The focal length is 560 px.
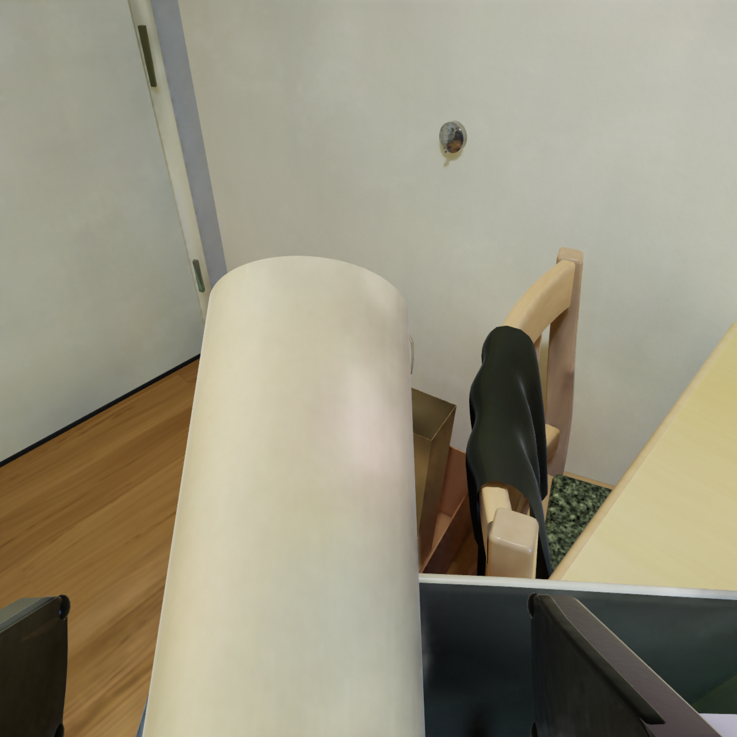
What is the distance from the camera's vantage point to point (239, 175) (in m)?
1.498

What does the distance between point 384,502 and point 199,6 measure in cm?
151.3

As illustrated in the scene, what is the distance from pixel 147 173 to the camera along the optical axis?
144.9cm

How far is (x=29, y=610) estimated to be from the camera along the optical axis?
2.81 inches

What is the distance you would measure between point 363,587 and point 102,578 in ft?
4.671

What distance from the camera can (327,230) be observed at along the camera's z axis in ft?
4.434

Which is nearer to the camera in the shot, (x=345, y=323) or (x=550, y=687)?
(x=550, y=687)

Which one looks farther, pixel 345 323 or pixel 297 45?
pixel 297 45

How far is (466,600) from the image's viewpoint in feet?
0.417

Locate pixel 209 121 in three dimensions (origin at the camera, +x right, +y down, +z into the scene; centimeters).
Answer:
(-42.2, -65.6, 147.3)

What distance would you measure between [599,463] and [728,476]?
538mm

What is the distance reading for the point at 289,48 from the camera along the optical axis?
115.0 centimetres

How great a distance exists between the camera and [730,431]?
25.06 inches

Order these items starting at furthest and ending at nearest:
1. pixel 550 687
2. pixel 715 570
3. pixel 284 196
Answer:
pixel 284 196
pixel 715 570
pixel 550 687

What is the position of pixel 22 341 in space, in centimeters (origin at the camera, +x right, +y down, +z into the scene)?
(-88.0, -6.9, 141.2)

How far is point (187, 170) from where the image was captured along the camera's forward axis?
60.79 inches
